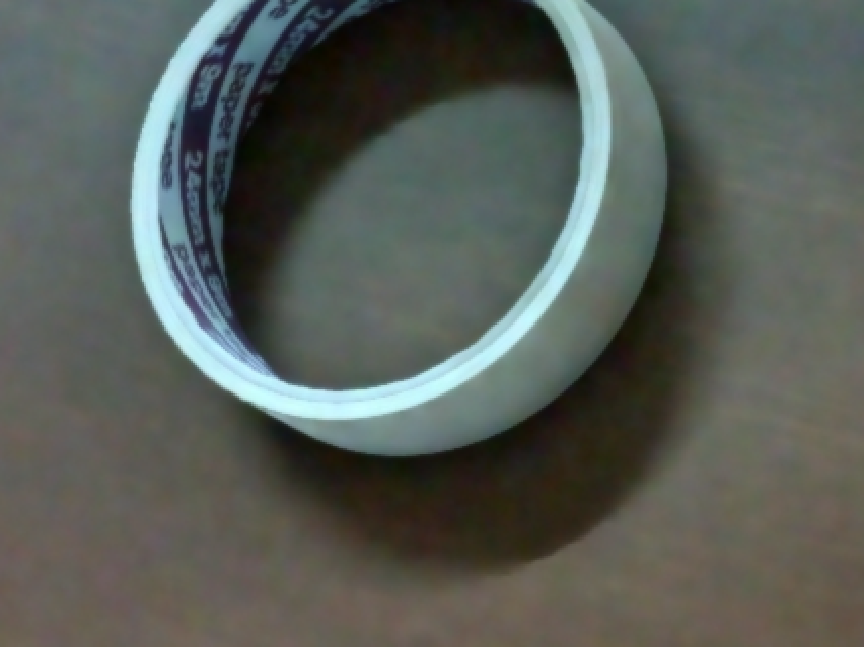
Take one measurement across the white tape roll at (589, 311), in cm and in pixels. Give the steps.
Real span ≈ 9.3 cm
Edges: (176, 51), (624, 319)
Span in the image = sqrt((624 - 176)^2 + (319 - 51)^2) = 522 px
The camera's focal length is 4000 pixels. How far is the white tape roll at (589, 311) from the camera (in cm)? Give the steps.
Depth = focal length * real span / span in the image = 4000 * 9.3 / 522 = 71.3 cm
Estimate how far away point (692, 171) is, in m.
0.676
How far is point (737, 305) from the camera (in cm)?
66.4
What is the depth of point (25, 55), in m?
0.744
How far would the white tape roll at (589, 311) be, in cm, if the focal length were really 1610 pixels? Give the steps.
Depth = focal length * real span / span in the image = 1610 * 9.3 / 522 = 28.7 cm
